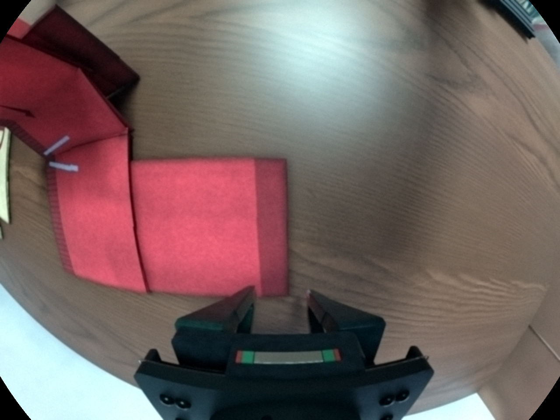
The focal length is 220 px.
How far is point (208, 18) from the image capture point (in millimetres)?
143

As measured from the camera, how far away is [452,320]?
213mm

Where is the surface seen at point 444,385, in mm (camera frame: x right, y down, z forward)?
(319, 341, 255)

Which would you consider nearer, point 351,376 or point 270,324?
point 351,376

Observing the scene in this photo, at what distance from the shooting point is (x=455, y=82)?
15.2cm

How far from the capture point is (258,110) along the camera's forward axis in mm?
164

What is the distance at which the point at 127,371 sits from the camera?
0.238m

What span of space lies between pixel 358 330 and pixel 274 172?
4.96 inches

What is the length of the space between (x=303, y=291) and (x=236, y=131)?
151 mm

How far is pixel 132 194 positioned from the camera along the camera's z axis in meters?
0.172

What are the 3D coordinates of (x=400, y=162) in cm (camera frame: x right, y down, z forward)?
(10.4, -4.1, 17.2)

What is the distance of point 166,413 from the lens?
0.053 metres

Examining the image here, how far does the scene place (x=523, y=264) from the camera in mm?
200

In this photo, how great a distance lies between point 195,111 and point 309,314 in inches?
6.94

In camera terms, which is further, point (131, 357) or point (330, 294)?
point (131, 357)

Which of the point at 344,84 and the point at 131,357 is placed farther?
the point at 131,357

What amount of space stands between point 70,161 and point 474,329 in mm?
581
